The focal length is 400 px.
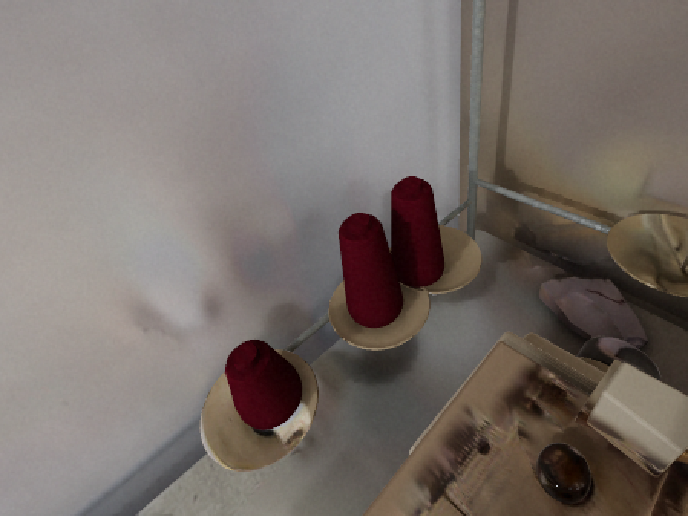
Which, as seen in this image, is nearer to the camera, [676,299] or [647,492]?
[647,492]

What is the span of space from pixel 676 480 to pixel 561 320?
284 millimetres

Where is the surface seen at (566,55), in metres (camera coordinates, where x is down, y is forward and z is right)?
(-0.224, 0.402, 0.246)

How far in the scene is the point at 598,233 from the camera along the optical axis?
0.507m

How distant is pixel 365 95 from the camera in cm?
43.2

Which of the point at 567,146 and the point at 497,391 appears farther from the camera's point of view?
the point at 567,146

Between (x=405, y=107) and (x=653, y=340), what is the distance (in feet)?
1.288

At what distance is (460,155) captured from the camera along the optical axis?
61.2 centimetres

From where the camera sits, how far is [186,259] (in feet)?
1.287

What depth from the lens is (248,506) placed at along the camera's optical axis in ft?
1.373

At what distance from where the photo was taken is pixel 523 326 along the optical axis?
0.486 m

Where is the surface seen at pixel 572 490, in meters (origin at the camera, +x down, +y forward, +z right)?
(0.113, 0.206, 0.115)

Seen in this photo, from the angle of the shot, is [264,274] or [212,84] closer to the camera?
[212,84]

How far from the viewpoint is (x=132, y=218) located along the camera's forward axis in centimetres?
33.9

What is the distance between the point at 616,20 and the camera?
0.348 meters

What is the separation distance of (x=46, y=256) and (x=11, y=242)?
2.4 centimetres

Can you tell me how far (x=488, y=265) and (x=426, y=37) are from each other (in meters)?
0.314
